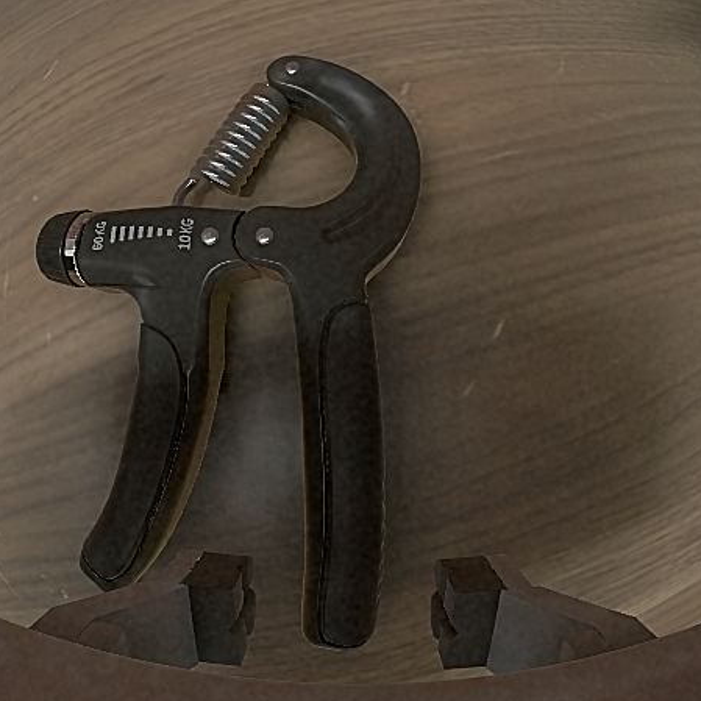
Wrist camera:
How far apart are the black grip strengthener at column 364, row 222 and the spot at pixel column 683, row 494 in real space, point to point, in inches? 5
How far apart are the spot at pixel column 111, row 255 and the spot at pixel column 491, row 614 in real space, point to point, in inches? 4
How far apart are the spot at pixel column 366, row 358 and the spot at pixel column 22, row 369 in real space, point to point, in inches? 4
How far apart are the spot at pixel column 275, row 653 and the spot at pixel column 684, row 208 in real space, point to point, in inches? 8
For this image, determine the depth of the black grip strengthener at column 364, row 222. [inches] 4
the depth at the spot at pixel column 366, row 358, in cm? 10
